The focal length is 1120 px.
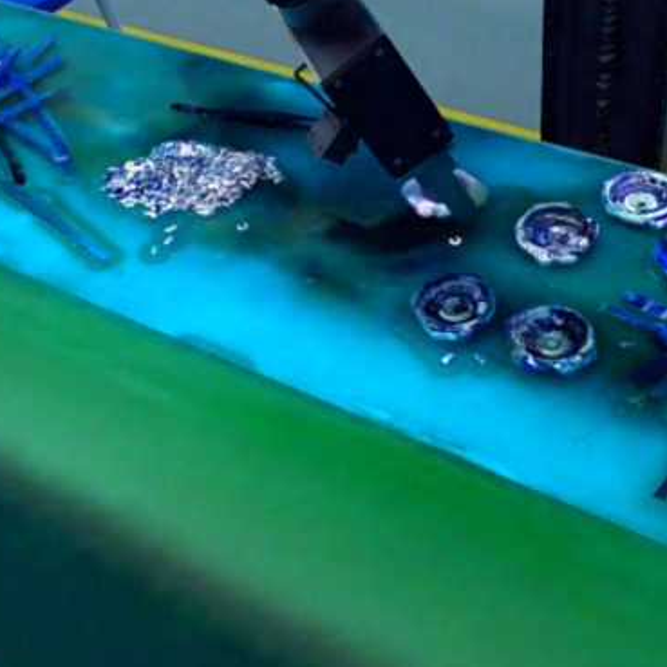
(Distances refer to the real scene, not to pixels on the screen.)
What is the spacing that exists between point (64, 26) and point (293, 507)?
0.584 metres

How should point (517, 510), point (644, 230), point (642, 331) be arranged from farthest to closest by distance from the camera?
point (644, 230)
point (642, 331)
point (517, 510)

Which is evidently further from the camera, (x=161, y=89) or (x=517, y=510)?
(x=161, y=89)

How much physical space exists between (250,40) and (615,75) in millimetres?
1307

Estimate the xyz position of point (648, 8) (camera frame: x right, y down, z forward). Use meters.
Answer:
(0.318, -0.329, 1.149)

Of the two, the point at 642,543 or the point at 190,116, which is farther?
the point at 190,116

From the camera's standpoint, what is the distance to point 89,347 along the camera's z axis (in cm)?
71.8

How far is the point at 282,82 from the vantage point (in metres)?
0.897

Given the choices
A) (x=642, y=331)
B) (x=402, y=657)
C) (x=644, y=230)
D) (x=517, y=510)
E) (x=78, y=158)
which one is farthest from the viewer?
(x=78, y=158)

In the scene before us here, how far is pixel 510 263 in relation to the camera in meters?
0.722

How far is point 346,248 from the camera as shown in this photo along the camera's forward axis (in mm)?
750

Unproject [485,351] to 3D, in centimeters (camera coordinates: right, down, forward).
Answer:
(9.1, 1.1, 67.2)

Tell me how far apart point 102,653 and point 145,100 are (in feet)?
1.614

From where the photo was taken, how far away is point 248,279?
29.18 inches

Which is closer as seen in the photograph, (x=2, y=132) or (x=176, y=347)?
(x=176, y=347)

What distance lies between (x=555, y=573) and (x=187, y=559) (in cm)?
19.4

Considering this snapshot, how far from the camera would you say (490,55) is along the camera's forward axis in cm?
223.7

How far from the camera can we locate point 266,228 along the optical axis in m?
0.775

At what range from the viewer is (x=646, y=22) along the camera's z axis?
3.809 feet

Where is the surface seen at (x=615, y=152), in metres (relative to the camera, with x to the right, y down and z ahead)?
(0.322, -0.206, 1.293)

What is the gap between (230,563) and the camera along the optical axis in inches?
23.30

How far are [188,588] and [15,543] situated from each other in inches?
4.28

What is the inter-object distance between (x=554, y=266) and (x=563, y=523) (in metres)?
0.193
